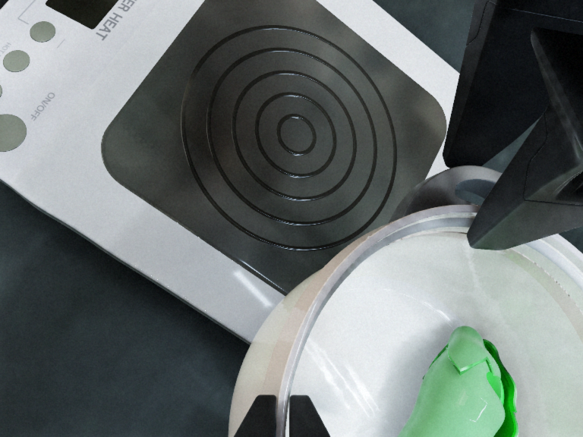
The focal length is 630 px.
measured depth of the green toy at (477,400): 18.4 centimeters
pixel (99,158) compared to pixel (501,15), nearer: pixel (501,15)
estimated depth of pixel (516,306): 20.2 centimeters
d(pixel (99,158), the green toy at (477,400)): 14.2 centimeters
